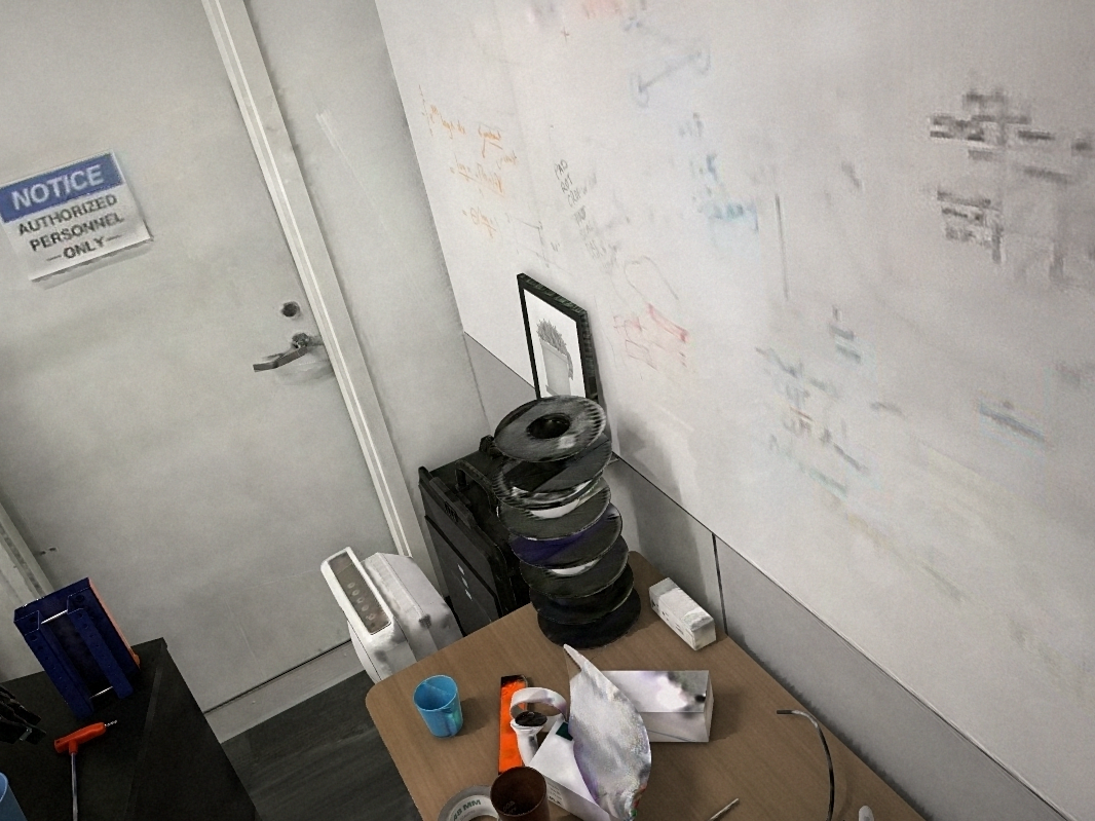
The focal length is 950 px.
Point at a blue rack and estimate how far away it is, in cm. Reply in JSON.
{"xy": [86, 655], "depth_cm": 157.2}
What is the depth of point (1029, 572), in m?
0.993
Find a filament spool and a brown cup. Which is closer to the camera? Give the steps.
Filament spool: pixel (566, 553), depth ≈ 167.2 cm
Brown cup: pixel (528, 805), depth ≈ 143.3 cm
Comparison: 143.3 < 167.2
Answer: brown cup
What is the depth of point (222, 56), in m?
2.124
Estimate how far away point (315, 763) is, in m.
2.592
